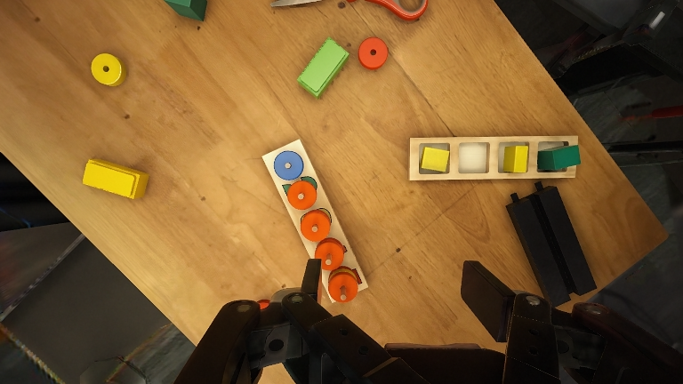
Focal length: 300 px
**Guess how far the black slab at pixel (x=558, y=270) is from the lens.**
roughly 39 cm

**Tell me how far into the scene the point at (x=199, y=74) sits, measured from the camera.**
roughly 38 cm

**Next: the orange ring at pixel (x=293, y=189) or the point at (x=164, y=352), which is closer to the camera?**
the orange ring at pixel (x=293, y=189)

